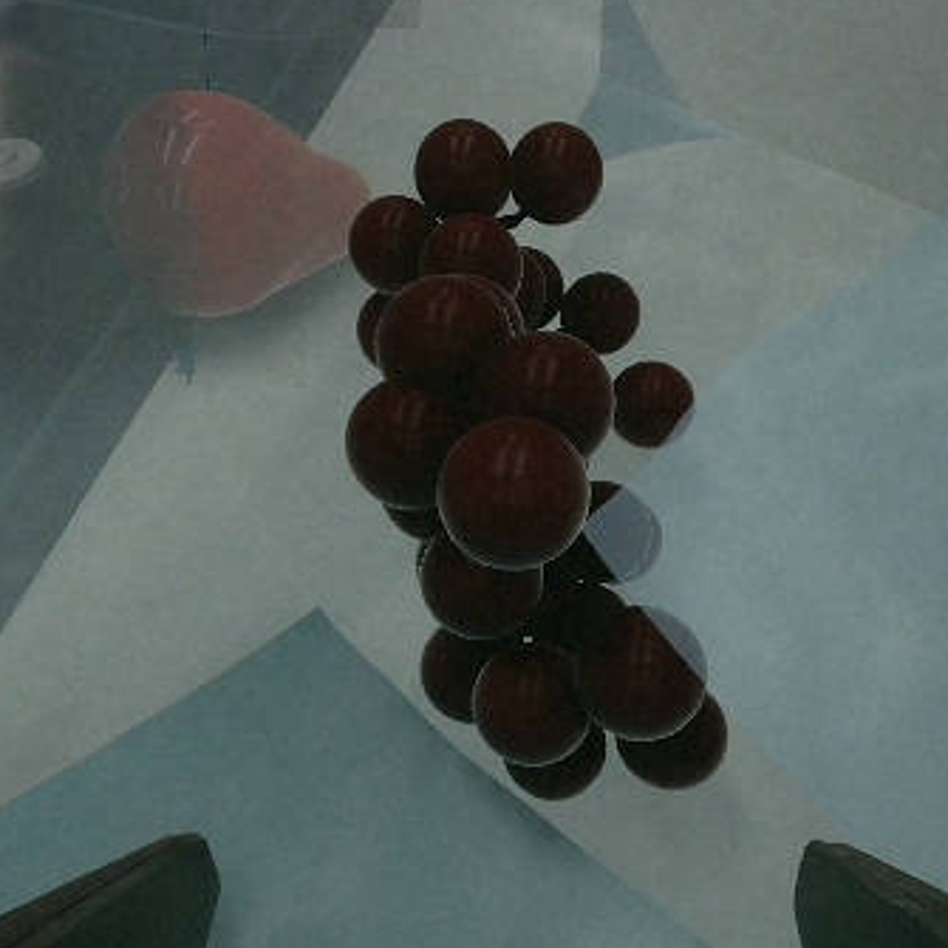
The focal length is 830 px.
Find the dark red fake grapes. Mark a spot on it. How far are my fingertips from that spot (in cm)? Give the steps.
Where the fingertips would meet: pixel (505, 826), depth ≈ 10.8 cm
Dark red fake grapes: pixel (423, 445), depth ≈ 11.8 cm
Ahead = object depth - fingertip depth = 11.8 - 10.8 = 1.0 cm
Right of the fingertips ≈ -1.2 cm
Down from the fingertips ≈ -5.1 cm
Total distance = √(ahead² + right² + down²) = √(1.0² + (-1.2)² + (-5.1)²) = 5.3 cm
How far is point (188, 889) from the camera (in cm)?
10.3
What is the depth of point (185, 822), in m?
0.138
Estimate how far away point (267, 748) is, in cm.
15.4
